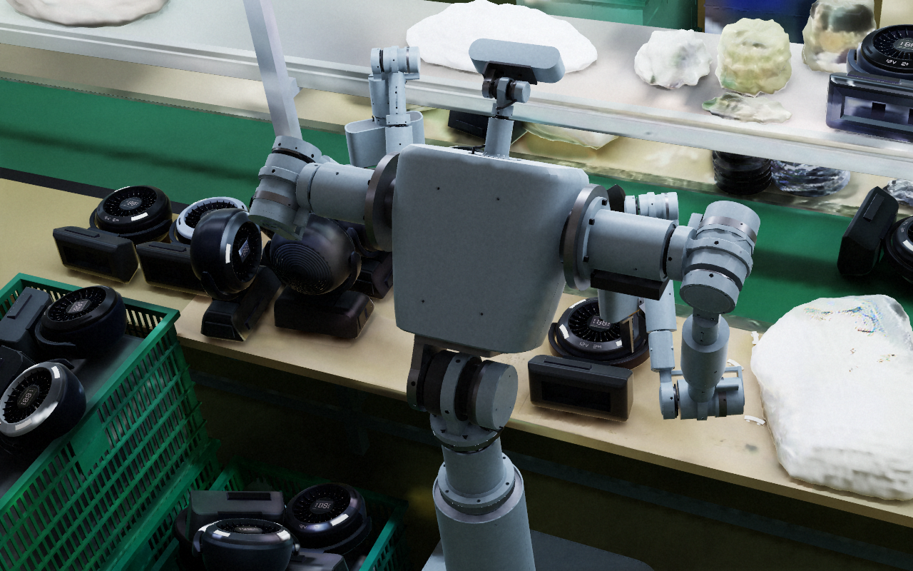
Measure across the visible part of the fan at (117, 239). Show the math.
True size ≈ 28.1 cm
Edges: (70, 269), (171, 206)
Size in pixels = √((171 - 70)² + (269 - 206)²) = 119 px
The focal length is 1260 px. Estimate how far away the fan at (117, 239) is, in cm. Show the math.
Distance from the camera = focal length · true size / size in pixels = 1260 · 28.1 / 119 = 297.5 cm
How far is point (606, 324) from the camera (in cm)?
255.0
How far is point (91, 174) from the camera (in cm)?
342.6
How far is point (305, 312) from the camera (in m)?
2.743
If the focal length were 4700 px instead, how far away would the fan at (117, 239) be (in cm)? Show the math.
Distance from the camera = focal length · true size / size in pixels = 4700 · 28.1 / 119 = 1109.8 cm
